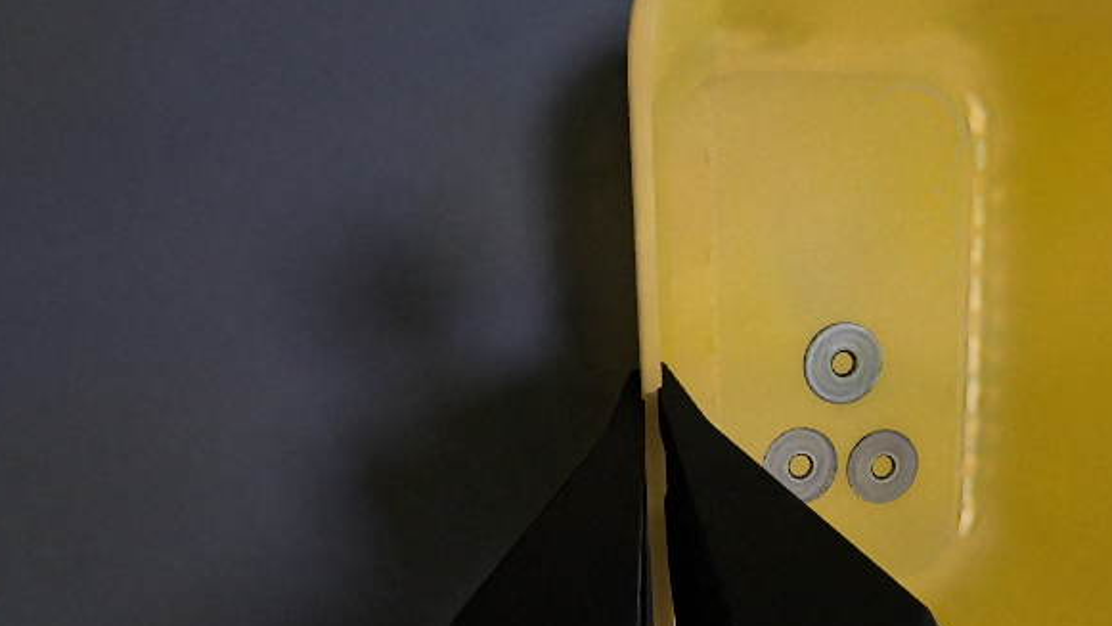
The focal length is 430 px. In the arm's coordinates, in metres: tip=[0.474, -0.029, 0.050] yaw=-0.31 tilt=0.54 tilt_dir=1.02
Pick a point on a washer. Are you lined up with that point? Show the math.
Washer: pixel (904, 469)
Where the gripper would land: (620, 347)
Offset right in the image ~ 0.110 m
Offset up in the image ~ -0.053 m
Image right, in the arm's axes = (cos(yaw), sin(yaw)) = (cos(-0.31), sin(-0.31)) = (0.952, -0.305)
Image up, in the arm's axes = (-sin(yaw), cos(yaw)) = (0.305, 0.952)
Move = offset right * image right + offset up * image up = 0.110 * (0.952, -0.305) + (-0.053) * (0.305, 0.952) = (0.089, -0.084) m
New position = tip + move = (0.474, -0.029) + (0.089, -0.084) = (0.563, -0.113) m
Length of the move = sqrt(0.089**2 + (-0.084)**2) = 0.122 m
Lined up (within 0.02 m)? 0.122 >= 0.02, so no
